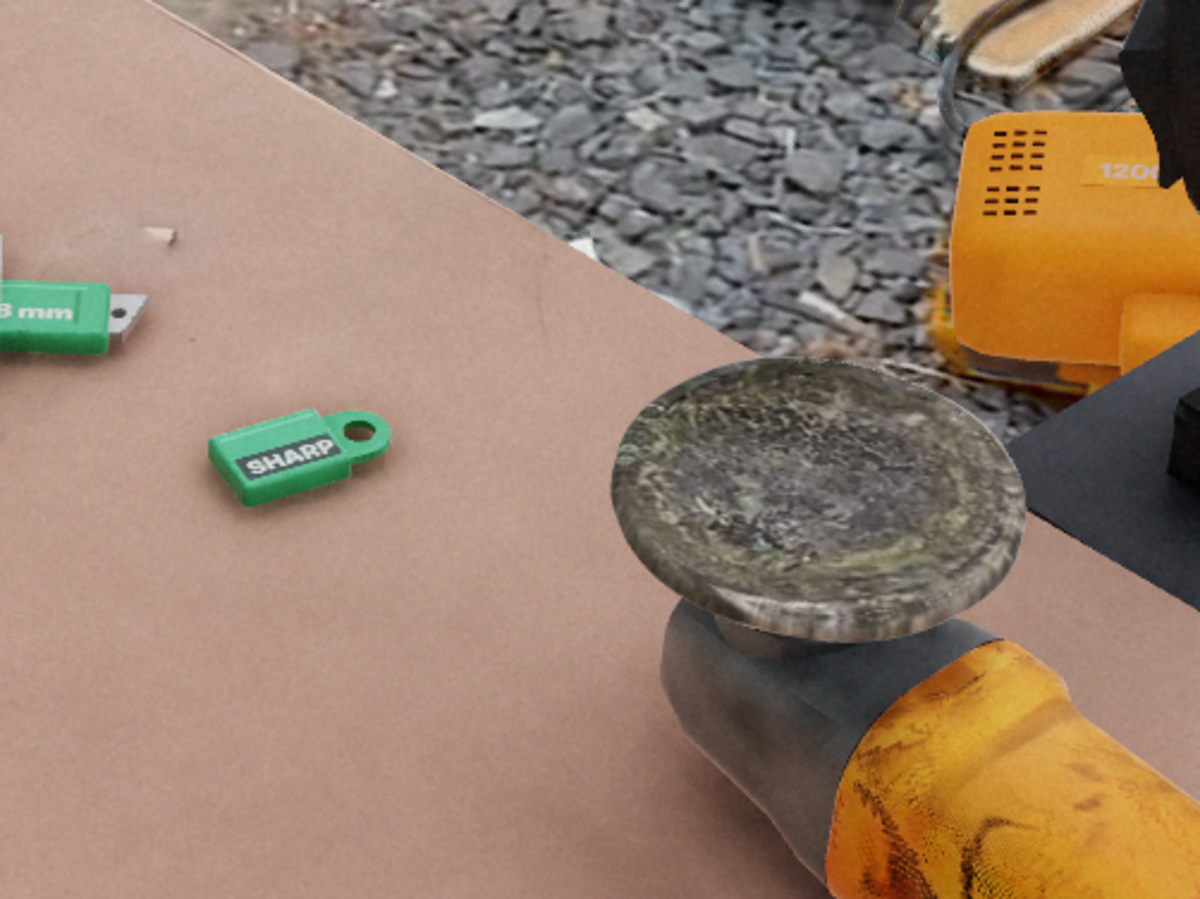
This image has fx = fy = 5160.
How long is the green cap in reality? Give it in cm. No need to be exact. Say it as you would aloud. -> five centimetres
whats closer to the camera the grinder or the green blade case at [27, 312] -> the grinder
